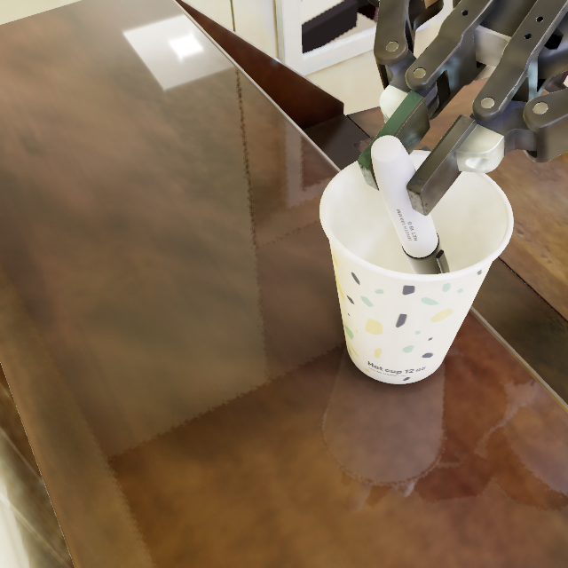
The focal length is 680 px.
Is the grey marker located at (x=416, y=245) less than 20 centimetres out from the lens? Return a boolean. False
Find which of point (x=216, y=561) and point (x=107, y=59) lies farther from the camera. point (x=107, y=59)
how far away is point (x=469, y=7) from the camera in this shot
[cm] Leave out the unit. 27.6
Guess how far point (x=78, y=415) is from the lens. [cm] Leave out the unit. 38.6
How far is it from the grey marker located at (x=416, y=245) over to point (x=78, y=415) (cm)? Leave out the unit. 21.3
